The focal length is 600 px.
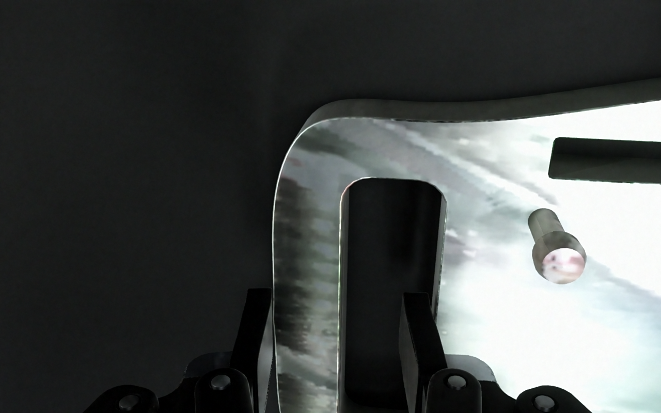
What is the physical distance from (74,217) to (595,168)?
16.3 centimetres

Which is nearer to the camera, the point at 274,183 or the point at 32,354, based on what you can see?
the point at 274,183

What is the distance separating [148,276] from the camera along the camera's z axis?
0.679ft

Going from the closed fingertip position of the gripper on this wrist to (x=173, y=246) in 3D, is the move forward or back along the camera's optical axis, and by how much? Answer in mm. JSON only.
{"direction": "forward", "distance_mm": 20}

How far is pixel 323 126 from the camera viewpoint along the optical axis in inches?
6.12

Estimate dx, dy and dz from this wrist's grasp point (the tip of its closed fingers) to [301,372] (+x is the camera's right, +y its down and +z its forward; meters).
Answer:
(-0.011, 0.019, 0.008)

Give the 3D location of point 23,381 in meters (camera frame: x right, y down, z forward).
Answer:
(-0.121, 0.069, 0.235)

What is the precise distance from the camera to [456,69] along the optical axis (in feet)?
0.542

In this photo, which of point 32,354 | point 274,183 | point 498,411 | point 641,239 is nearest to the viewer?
point 498,411

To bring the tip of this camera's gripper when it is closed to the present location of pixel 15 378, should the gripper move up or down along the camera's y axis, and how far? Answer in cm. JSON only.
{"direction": "down", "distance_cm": 3.4}

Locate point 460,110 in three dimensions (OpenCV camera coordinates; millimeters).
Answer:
(35, -26, 159)

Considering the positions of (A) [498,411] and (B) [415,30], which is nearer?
(A) [498,411]

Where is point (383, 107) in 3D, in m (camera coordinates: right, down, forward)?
(0.015, -0.027, 0.163)

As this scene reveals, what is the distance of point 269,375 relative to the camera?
17.0 centimetres

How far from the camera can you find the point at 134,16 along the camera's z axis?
17.1 centimetres

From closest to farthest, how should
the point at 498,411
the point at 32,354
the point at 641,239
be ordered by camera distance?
the point at 498,411, the point at 641,239, the point at 32,354

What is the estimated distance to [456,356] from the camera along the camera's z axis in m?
0.150

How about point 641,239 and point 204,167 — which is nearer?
point 641,239

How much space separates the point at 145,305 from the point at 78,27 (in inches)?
3.76

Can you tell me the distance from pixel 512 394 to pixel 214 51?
0.443 feet

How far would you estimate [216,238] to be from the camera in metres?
0.197

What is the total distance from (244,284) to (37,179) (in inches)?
3.01

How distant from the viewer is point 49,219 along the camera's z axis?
20.3 centimetres

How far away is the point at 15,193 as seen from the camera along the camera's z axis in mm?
201

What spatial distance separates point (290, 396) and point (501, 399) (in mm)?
80

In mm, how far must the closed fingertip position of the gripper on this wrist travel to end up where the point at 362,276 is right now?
20

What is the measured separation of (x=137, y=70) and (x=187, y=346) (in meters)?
0.099
